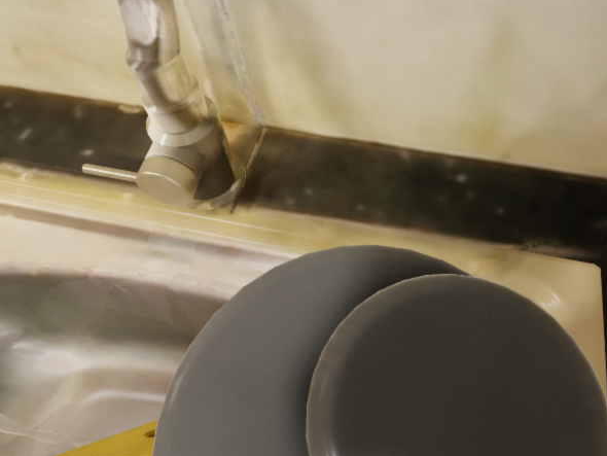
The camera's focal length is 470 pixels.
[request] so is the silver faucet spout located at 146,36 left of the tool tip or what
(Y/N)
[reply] Y
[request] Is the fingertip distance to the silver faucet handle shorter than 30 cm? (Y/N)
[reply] Y
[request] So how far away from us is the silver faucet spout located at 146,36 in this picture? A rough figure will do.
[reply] 22 cm
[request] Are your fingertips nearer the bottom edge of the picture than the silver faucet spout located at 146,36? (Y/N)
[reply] Y
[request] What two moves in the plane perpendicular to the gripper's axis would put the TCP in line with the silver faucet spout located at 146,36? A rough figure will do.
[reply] left by 9 cm and up by 7 cm
